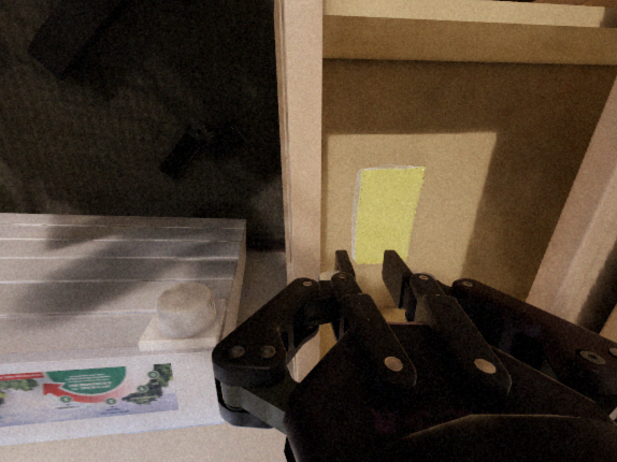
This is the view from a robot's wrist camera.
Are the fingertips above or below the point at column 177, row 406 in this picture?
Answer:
above
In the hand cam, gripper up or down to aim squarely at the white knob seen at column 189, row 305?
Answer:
down
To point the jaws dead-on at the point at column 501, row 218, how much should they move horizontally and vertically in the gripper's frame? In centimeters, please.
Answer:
right: 21.9 centimetres, then down: 1.5 centimetres
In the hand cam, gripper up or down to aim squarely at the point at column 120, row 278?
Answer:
down
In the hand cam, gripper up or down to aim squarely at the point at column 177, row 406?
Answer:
down
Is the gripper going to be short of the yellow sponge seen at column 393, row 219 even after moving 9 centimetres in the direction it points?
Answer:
yes
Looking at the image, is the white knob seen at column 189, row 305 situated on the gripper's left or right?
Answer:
left
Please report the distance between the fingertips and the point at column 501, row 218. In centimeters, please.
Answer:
28.2 centimetres
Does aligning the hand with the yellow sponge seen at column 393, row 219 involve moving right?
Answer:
yes
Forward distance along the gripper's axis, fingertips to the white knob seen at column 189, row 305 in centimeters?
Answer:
7.5 centimetres
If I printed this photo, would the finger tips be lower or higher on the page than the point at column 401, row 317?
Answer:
higher
